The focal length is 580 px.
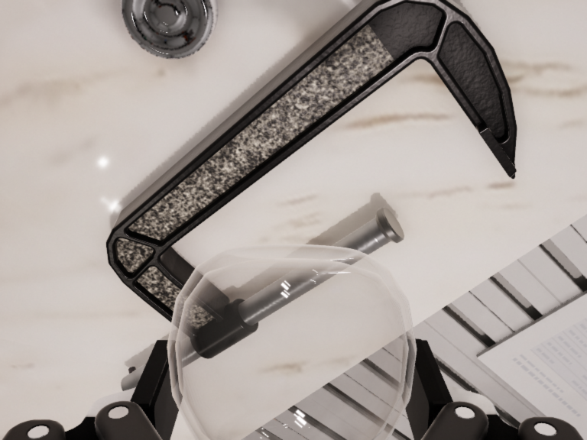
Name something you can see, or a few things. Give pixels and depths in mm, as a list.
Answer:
- clear glass jar (237,331): 149 mm

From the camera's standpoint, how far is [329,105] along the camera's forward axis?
0.338m

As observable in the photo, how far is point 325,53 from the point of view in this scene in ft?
1.036

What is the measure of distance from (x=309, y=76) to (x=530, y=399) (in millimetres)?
371

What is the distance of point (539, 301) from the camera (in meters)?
0.460

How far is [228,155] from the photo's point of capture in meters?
0.357

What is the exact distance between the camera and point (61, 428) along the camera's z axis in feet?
0.474

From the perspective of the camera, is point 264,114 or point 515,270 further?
point 515,270

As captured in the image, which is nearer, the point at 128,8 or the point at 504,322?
the point at 128,8

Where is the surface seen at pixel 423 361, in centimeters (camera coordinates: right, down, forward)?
(3.9, 4.3, 17.6)

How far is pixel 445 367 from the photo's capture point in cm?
52.2

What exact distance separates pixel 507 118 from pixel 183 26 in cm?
19.1

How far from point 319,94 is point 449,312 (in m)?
0.241

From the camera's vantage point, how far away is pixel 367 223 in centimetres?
39.1

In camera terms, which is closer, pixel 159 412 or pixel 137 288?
pixel 159 412

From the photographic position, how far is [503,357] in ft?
1.612

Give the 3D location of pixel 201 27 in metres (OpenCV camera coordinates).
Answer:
(-0.051, -0.106, 0.319)

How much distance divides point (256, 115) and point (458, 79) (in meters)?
0.117
